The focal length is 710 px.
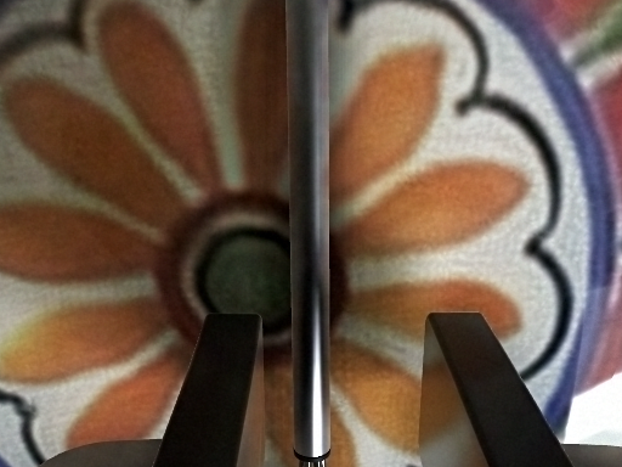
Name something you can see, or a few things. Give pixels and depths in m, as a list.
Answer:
- metal whisk (306,425): 0.095 m

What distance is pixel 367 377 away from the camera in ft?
0.350

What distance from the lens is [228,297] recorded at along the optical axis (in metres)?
0.102

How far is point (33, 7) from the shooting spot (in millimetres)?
90

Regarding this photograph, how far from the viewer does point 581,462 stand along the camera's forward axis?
2.57 inches

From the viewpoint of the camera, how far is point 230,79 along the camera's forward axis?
0.306 feet

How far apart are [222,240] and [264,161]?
0.042 ft

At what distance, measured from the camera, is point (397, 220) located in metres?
0.099

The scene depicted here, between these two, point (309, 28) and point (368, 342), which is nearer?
point (309, 28)

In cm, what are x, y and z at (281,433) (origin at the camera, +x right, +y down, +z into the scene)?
(-0.5, 3.1, 10.9)

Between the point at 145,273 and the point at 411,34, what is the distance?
49 mm

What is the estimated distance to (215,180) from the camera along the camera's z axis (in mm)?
97

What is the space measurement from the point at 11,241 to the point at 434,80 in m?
0.062

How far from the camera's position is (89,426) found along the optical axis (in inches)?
4.28

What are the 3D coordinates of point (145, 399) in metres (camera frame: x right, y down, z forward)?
(-0.025, 0.025, 0.107)

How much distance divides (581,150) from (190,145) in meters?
0.052

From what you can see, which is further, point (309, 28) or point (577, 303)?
point (577, 303)
